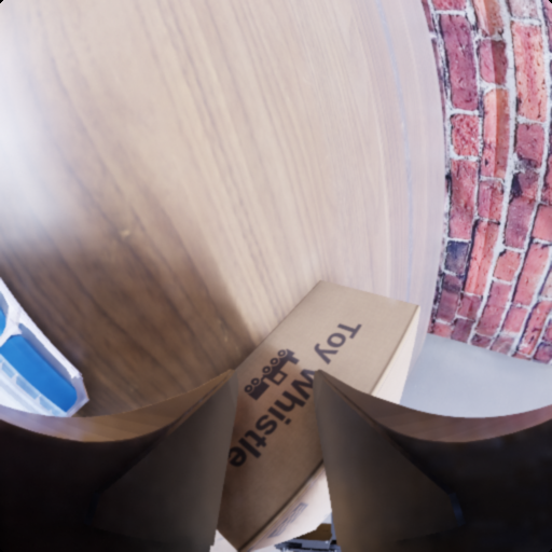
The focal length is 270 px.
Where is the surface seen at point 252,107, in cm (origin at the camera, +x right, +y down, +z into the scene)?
(-1.0, -7.4, 10.1)

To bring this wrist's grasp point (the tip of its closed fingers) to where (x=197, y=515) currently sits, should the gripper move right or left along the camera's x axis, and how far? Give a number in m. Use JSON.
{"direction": "left", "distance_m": 0.019}

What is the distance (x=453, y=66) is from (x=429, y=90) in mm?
121

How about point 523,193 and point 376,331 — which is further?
point 523,193

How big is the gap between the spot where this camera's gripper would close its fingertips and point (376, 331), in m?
0.056

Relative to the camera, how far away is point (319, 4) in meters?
0.105

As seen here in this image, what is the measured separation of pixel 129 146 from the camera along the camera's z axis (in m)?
0.071

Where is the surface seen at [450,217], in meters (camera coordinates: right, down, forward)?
(0.393, -0.133, 0.506)

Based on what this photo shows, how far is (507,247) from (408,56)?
18.52 inches

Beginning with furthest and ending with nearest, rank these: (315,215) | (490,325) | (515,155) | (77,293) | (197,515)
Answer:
(490,325) > (515,155) > (315,215) > (77,293) > (197,515)

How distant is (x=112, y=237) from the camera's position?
0.076 metres

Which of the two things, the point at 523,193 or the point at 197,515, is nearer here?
the point at 197,515

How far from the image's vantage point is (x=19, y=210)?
0.166ft

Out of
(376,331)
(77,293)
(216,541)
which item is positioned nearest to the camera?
(77,293)

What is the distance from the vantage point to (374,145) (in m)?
0.189

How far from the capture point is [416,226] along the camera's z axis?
332 mm

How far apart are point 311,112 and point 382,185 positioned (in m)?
0.115

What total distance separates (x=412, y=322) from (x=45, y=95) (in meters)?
0.176

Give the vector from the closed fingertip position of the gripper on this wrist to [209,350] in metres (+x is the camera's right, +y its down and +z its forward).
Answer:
(-0.031, -0.008, 0.012)

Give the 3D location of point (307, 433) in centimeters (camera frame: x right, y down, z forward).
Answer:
(1.3, 6.4, 9.5)

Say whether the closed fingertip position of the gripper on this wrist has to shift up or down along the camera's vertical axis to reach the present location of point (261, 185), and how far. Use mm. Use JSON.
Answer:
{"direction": "up", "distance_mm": 84}

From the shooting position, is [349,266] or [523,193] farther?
[523,193]

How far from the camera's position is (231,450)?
0.317 feet

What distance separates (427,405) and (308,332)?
0.721m

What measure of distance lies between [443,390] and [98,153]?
2.884 ft

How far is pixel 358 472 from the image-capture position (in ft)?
0.152

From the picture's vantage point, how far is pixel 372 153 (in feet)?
0.620
